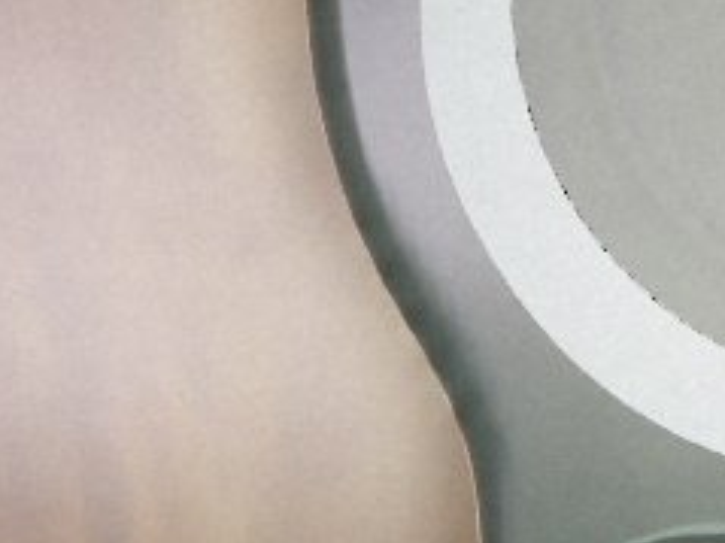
Query: Find out if pixel 298,47 is farther than 24 cm from the camera
(yes/no)
Result: no
Query: Is pixel 444,380 or pixel 68,459 the nearer one?
Result: pixel 444,380
Query: From the camera, how far is pixel 681,323, in cm? Just the number.
Result: 14.8
Query: depth from camera for pixel 98,125
[cm] Just the number.
Result: 19.3
